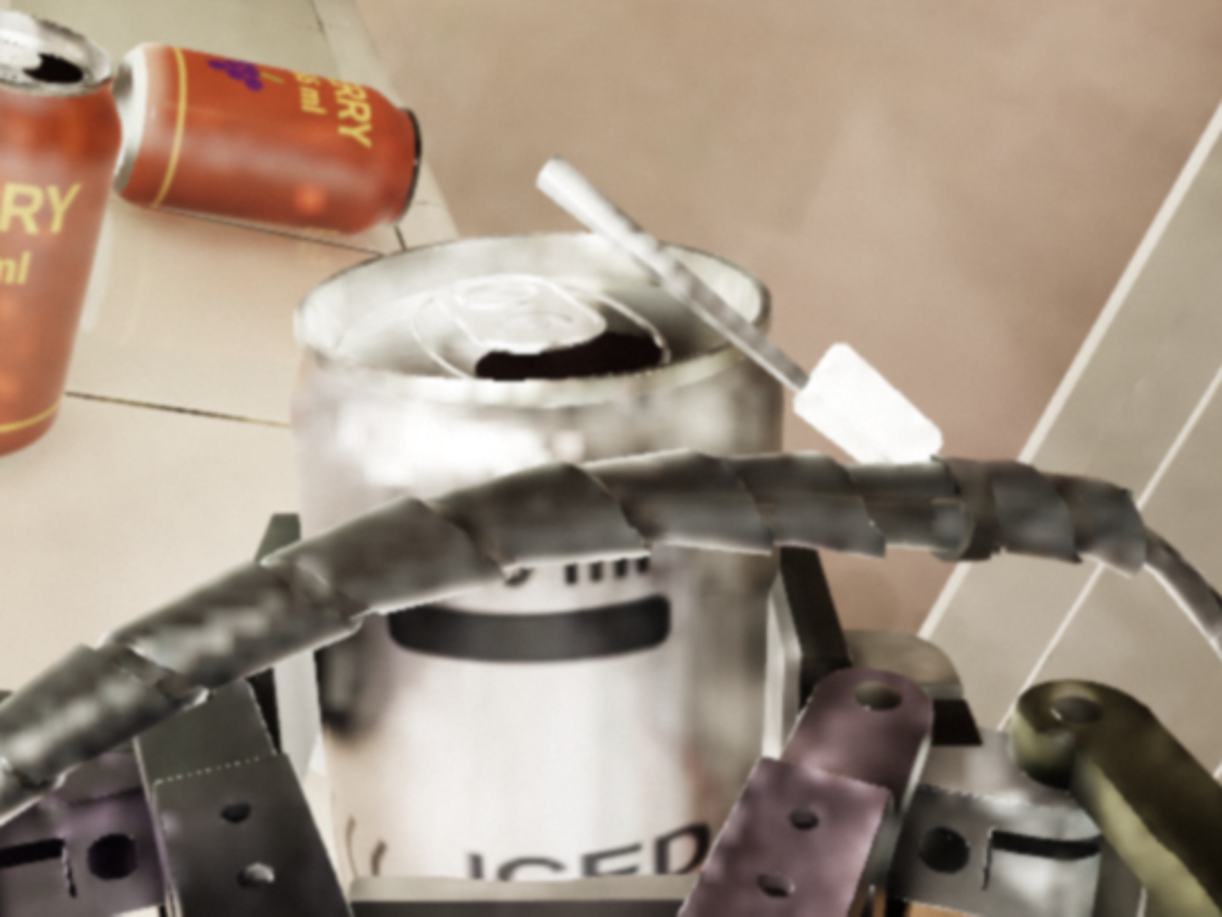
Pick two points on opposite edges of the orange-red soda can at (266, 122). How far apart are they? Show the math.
Physical size ≈ 6.5 cm
Edge pixels: (250, 221), (276, 67)
Apparent size = √((276 - 250)² + (221 - 67)²) = 156 px
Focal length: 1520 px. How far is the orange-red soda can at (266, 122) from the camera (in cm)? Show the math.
Distance = focal length × physical size / apparent size = 1520 × 6.5 / 156 = 63.3 cm
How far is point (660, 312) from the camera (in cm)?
18.1
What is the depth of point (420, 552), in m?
0.13
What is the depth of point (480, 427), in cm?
15.2
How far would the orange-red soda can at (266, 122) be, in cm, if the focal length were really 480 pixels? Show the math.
Distance = focal length × physical size / apparent size = 480 × 6.5 / 156 = 20.0 cm
